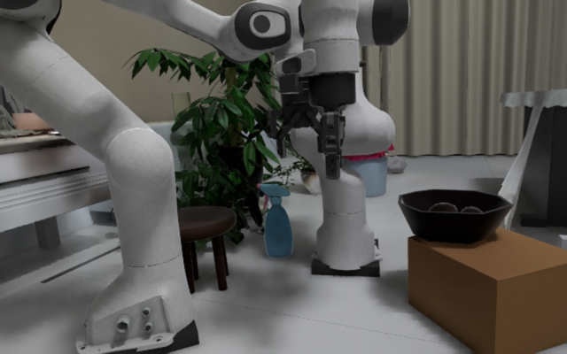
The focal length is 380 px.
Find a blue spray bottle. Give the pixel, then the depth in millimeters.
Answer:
(274, 240), 1076 millimeters

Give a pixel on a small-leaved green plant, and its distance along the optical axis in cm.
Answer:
(306, 164), 185.3 cm

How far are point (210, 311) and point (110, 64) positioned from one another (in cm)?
129.5

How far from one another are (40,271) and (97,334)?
0.593 m

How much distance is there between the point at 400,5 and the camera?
0.605 meters

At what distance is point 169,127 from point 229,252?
61.5 cm

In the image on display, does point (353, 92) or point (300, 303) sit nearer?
point (353, 92)

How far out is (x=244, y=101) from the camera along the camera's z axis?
142.7 cm

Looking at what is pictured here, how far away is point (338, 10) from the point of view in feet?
1.789

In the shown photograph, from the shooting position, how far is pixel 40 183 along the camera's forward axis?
3.337 ft

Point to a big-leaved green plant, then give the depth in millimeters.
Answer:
[231,133], 1546 millimeters

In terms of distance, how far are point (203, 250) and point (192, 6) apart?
2.393ft

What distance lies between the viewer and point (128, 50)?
1.750 m

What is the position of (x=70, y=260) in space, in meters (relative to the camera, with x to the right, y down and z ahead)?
(-0.671, 0.264, 1.187)

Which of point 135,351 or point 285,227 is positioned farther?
point 285,227

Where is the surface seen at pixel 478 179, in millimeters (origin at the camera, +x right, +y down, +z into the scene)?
(1008, 11, 1944)

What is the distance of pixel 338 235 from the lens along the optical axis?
0.937 metres

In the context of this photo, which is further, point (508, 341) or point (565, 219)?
point (565, 219)

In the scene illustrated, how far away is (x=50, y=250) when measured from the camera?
129.9 cm

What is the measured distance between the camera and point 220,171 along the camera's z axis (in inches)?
52.34
